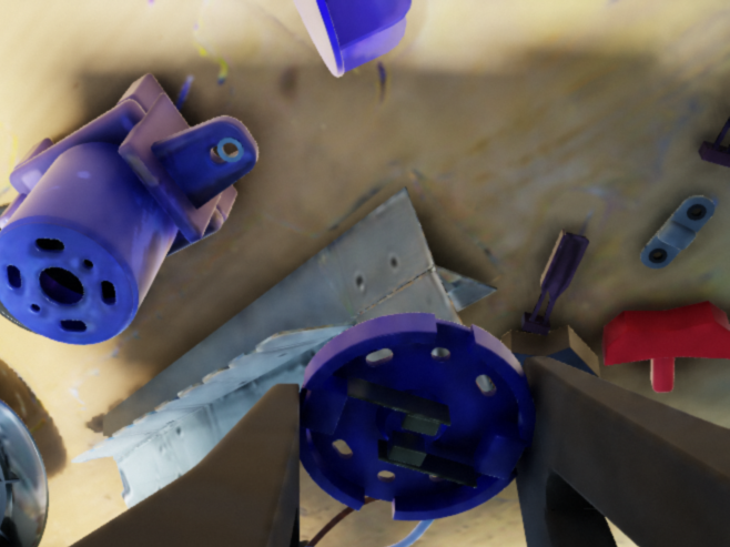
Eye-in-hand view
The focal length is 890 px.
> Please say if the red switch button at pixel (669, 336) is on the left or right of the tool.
Right
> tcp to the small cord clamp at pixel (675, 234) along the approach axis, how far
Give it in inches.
3.2 inches
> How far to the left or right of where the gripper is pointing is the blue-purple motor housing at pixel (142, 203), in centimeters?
4.3 centimeters left
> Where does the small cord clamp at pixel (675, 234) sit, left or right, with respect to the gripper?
Right
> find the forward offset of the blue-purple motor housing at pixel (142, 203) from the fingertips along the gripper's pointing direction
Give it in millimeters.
72 millimeters
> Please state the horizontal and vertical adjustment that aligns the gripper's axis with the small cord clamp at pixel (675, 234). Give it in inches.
2.5 inches right, 0.4 inches down
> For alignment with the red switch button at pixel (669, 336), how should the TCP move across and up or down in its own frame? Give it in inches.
2.6 inches right, 1.4 inches down
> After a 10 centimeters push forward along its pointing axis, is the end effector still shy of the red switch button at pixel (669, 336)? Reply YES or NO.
NO
